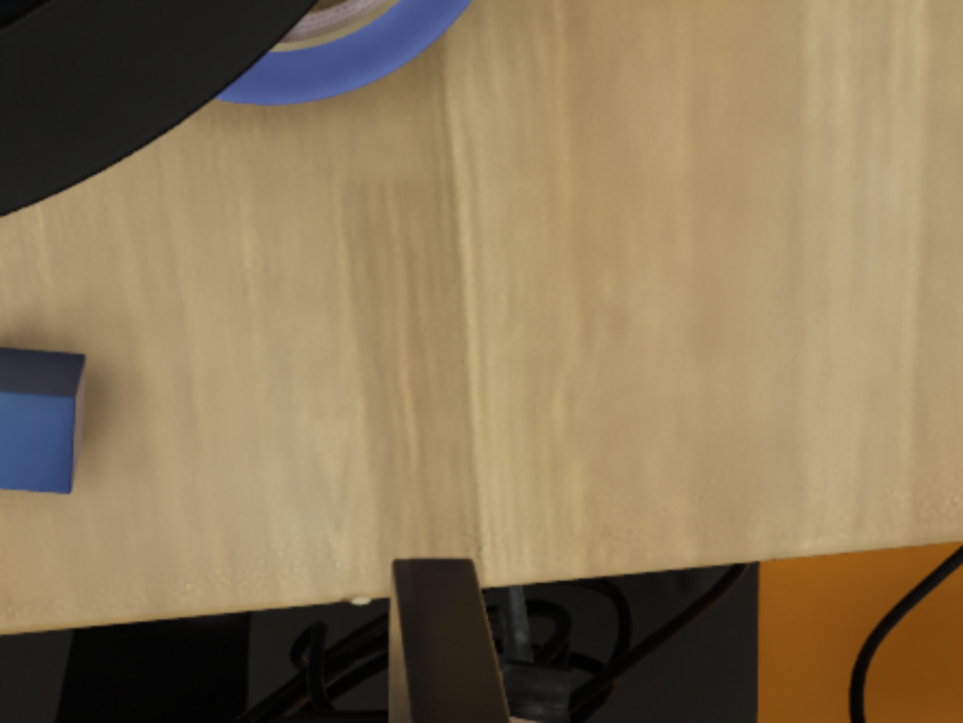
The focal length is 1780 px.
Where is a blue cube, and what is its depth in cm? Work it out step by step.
Pixel: (5, 391)
Edge pixels: (17, 489), (28, 349)
Size in pixels = sqrt((28 - 17)^2 + (489 - 349)^2) = 140 px
Actual size ≈ 3.5 cm
Distance from the camera = focal length * actual size / size in pixels = 1780 * 3.5 / 140 = 44.5 cm
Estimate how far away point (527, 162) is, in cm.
41.3
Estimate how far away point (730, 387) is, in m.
0.44
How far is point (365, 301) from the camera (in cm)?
42.8
